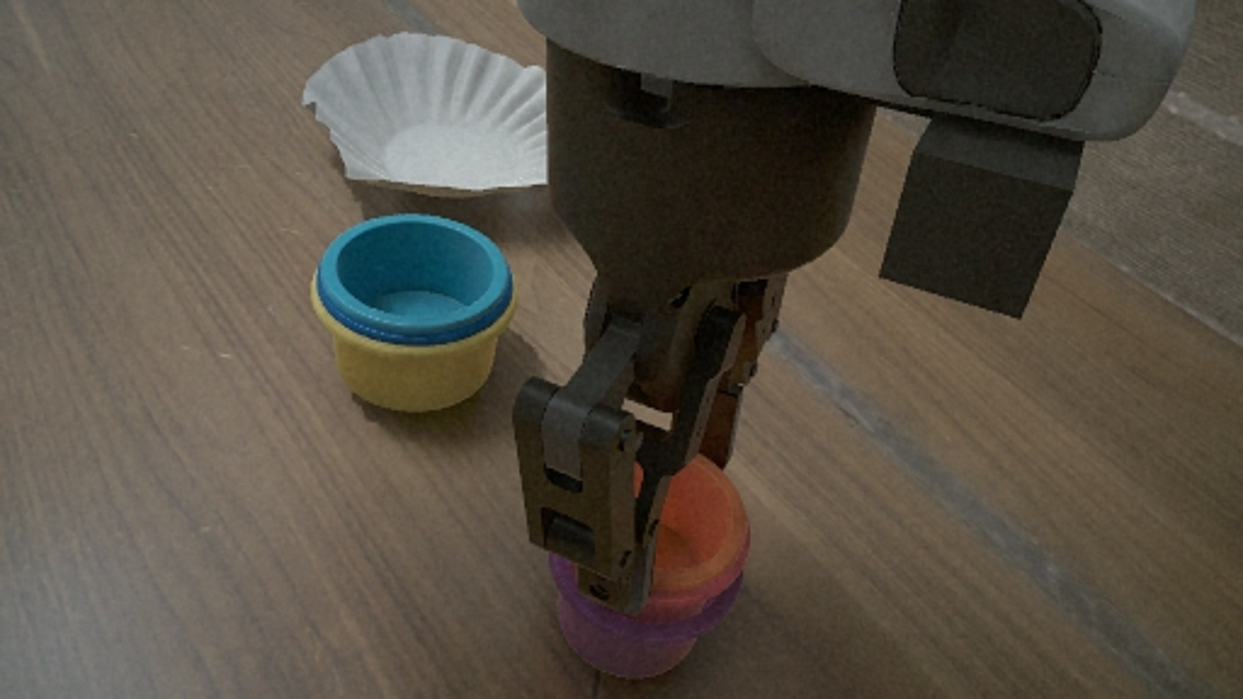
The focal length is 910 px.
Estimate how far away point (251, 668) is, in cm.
30.2
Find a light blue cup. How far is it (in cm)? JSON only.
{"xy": [396, 280], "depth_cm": 42.4}
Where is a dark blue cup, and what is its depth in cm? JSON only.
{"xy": [460, 331], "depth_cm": 36.6}
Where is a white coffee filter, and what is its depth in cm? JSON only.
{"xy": [423, 144], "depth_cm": 55.5}
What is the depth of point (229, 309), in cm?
42.5
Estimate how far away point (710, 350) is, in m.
0.22
